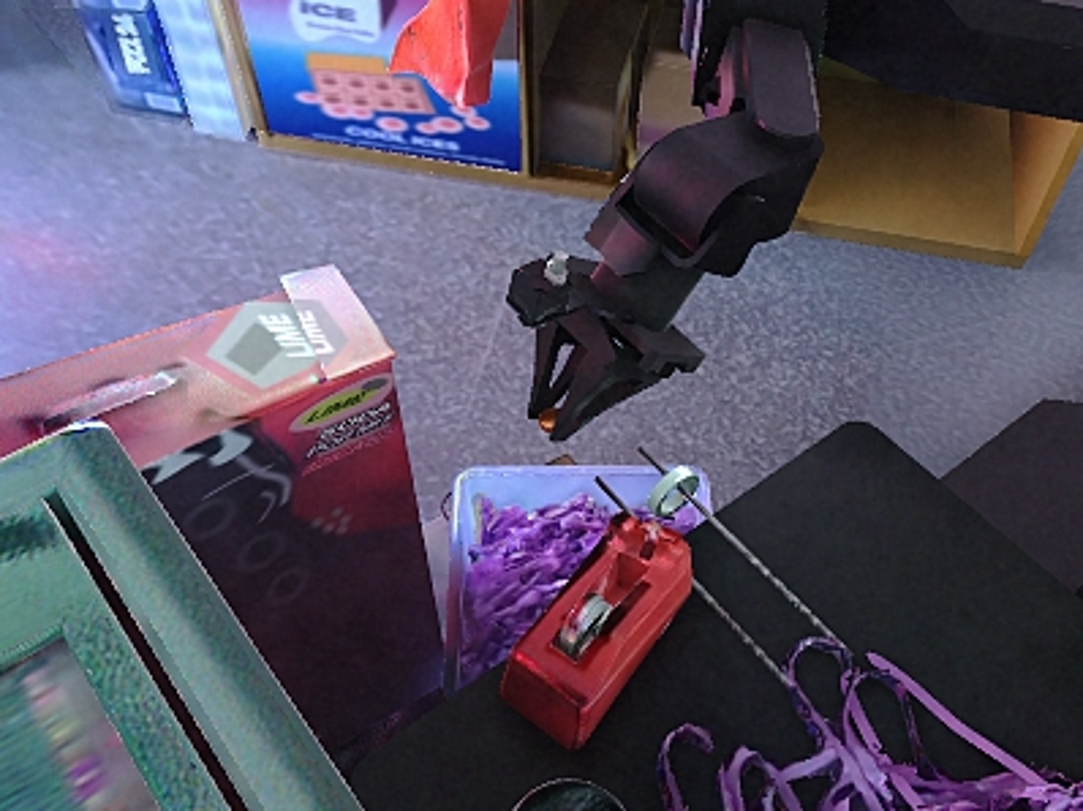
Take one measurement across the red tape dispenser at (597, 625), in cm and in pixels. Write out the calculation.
Actual size ~ 15.5 cm
Opposite edges: (530, 721), (667, 528)
Size in the image = sqrt((667 - 530)**2 + (721 - 528)**2) = 237 px
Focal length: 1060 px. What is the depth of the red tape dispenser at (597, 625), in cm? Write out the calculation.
Distance = focal length * actual size / size in the image = 1060 * 15.5 / 237 = 69.3 cm
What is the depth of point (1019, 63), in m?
0.778
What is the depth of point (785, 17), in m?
0.726
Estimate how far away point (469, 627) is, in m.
1.142
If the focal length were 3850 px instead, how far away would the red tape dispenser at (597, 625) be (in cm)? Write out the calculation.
Distance = focal length * actual size / size in the image = 3850 * 15.5 / 237 = 251.8 cm
